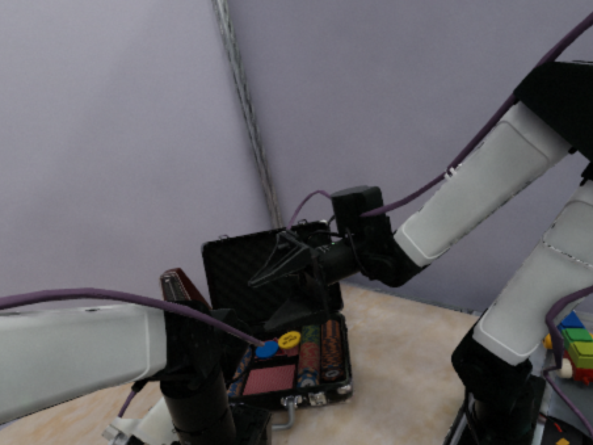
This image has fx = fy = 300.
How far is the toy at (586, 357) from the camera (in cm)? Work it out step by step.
Real size ≈ 3.7 cm
Opposite edges: (586, 368), (588, 342)
Size in the image = √((588 - 586)² + (368 - 342)²) = 26 px
Distance = focal length × real size / size in the image = 300 × 3.7 / 26 = 42.7 cm
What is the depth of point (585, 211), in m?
0.221
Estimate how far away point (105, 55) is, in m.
0.649
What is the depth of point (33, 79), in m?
0.576
